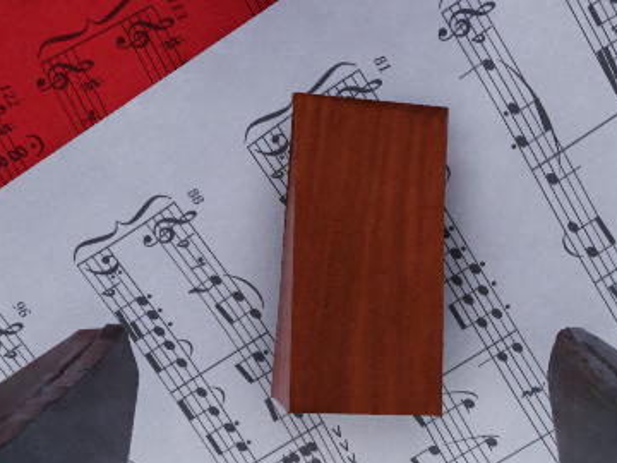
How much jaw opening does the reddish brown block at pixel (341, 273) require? 3.1 cm
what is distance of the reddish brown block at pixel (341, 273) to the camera 18.2 cm
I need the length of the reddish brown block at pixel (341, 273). 5.9 cm
